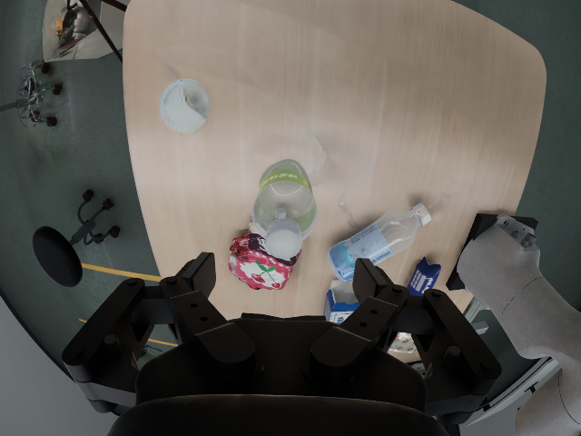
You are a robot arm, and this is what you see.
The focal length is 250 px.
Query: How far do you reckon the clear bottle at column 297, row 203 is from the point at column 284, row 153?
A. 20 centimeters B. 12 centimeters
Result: B. 12 centimeters
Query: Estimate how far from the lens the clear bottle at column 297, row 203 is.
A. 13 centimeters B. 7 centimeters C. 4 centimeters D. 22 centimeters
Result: D. 22 centimeters
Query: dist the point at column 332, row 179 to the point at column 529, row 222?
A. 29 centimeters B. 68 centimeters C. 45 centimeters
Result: C. 45 centimeters
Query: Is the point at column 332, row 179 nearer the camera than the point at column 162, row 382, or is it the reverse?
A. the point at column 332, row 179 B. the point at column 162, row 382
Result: B. the point at column 162, row 382
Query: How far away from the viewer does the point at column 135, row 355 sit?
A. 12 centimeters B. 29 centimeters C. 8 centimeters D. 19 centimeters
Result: C. 8 centimeters
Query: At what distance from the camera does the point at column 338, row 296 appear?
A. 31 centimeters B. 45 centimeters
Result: B. 45 centimeters
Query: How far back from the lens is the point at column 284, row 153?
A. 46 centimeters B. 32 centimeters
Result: B. 32 centimeters
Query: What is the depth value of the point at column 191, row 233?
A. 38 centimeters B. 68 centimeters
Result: A. 38 centimeters
